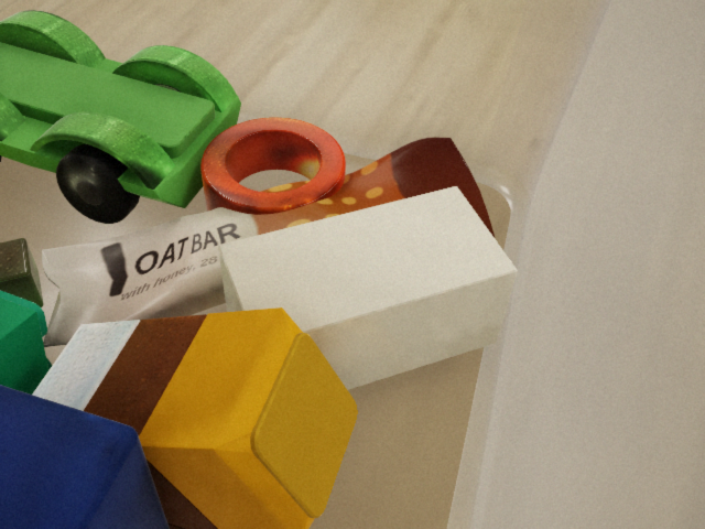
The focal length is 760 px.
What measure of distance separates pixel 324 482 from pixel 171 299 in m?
0.074

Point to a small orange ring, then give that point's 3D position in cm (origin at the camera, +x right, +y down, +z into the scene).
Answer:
(239, 142), at (-3.5, -3.8, 23.5)

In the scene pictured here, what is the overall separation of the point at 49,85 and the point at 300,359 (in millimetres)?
147

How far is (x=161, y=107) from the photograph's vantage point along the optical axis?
23.3 centimetres

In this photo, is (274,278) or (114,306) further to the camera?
(114,306)

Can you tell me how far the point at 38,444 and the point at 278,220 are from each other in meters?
0.103

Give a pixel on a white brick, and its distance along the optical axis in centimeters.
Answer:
[340, 291], 17.2 centimeters

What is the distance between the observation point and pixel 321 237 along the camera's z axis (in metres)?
0.184

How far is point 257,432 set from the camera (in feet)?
0.423

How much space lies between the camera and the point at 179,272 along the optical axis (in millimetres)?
201

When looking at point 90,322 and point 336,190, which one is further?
point 336,190

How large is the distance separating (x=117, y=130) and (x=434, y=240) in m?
0.096

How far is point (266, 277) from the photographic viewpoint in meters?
0.174

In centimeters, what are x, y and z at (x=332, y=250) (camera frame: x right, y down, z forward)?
(-0.5, -0.3, 18.1)

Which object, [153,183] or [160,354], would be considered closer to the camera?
[160,354]

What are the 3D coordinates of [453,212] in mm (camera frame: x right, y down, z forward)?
(25, -13, 191)

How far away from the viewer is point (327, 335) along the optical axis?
0.552 ft

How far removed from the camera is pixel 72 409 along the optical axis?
0.129 meters

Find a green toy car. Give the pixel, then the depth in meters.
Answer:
(79, 112), 0.219 meters

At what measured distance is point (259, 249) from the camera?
180 mm
